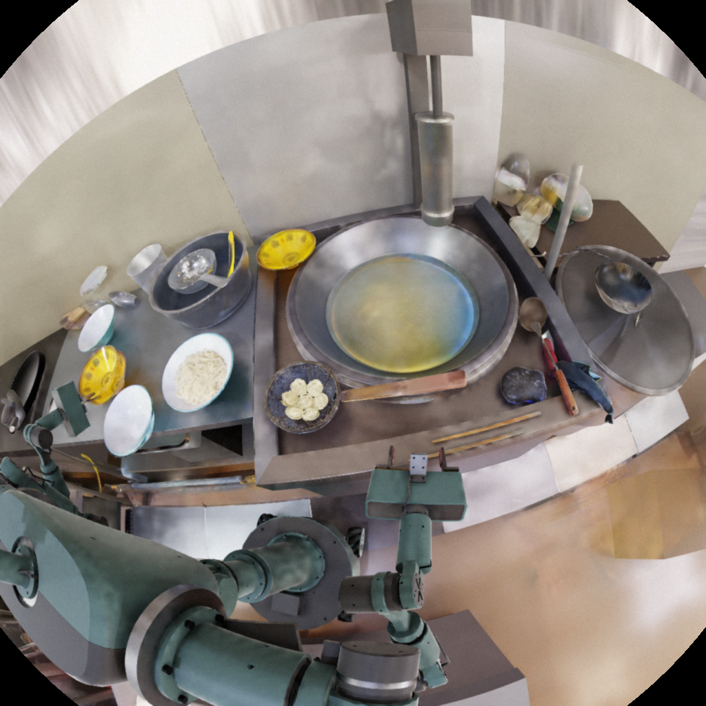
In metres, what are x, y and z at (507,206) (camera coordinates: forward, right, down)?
(1.073, 0.642, -0.610)

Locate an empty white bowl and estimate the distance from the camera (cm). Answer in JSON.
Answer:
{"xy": [122, 415], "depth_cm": 77.4}

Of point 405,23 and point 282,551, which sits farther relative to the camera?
point 282,551

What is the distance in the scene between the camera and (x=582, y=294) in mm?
796

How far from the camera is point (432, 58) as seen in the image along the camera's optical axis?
49.1 centimetres

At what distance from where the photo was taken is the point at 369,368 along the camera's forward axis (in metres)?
0.844

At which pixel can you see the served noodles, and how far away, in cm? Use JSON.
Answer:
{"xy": [198, 383], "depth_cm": 76.2}

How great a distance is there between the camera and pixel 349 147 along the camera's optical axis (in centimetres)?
86.1

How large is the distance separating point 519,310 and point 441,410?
0.353m

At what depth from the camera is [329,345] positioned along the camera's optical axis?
0.880 m

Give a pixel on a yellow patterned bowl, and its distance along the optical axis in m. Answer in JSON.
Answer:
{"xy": [94, 381], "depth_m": 0.819}

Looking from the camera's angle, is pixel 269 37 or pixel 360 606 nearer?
pixel 360 606

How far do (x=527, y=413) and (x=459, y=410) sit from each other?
0.168 metres

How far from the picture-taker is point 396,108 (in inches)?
29.76

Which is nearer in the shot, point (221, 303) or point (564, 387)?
point (564, 387)

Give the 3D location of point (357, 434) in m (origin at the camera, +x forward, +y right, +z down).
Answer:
(0.724, 0.011, 0.195)

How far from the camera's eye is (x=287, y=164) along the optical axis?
0.880 m

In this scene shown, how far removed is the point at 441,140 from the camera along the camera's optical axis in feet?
2.172

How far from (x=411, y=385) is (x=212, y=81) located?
3.276 feet

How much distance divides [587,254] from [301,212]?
3.559 ft

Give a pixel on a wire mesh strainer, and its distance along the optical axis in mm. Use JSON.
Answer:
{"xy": [436, 381], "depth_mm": 574}
